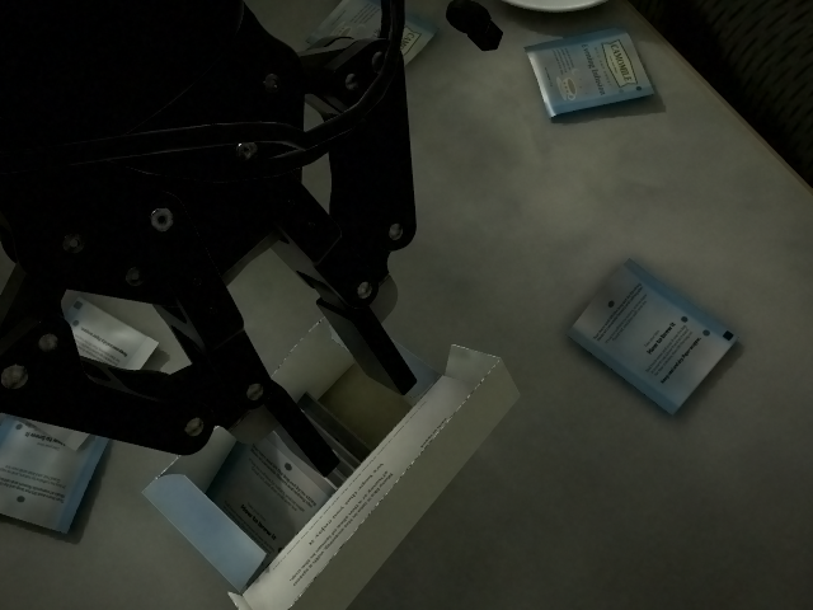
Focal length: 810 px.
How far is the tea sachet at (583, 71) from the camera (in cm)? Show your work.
Real size ≈ 7.3 cm
Endpoints: (537, 82), (638, 59)
Apparent size = √((638 − 537)² + (82 − 59)²) = 104 px
Depth = focal length × real size ÷ apparent size = 810 × 7.3 ÷ 104 = 56.9 cm
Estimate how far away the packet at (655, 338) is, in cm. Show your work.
Real size ≈ 7.6 cm
Endpoints: (597, 294), (704, 376)
Apparent size = √((704 − 597)² + (376 − 294)²) = 135 px
Depth = focal length × real size ÷ apparent size = 810 × 7.6 ÷ 135 = 45.6 cm
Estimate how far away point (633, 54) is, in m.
0.572
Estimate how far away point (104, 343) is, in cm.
48.2
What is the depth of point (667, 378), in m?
0.463
